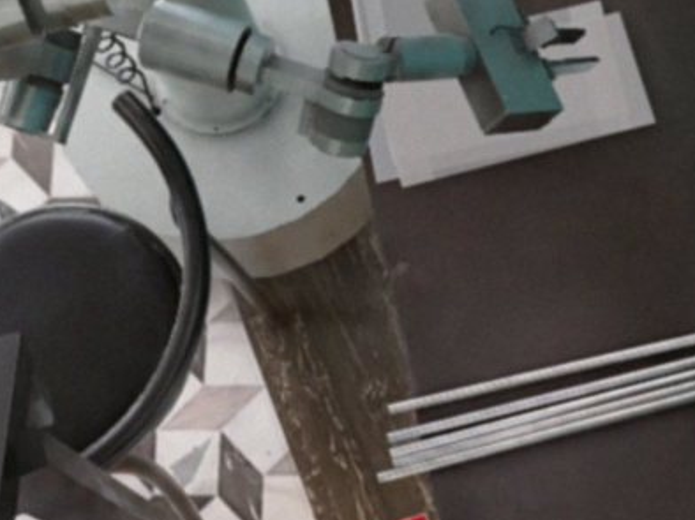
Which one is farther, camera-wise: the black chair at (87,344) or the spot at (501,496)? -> the black chair at (87,344)
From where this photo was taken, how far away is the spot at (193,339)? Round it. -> ~2.0 m
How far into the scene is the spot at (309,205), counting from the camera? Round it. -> ~2.4 m
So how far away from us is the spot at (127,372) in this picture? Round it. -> ~2.2 m
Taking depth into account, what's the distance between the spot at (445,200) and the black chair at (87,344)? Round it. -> ~0.6 m
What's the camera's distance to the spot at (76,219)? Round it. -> ~2.3 m
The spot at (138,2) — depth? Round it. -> ~2.1 m
